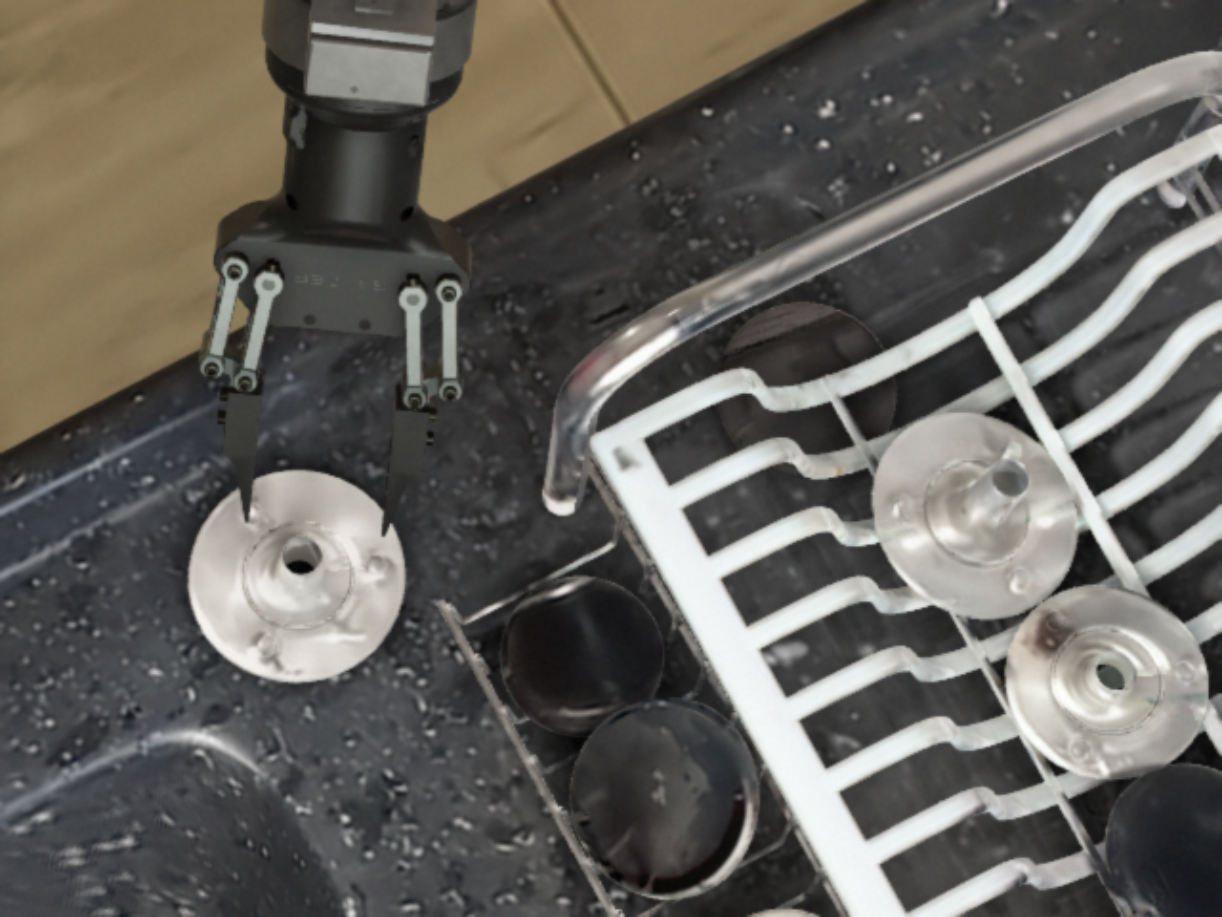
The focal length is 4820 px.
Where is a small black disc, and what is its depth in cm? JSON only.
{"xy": [552, 677], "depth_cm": 180.6}
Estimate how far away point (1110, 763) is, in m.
1.808
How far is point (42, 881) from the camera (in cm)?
183.5
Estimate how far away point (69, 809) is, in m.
1.814
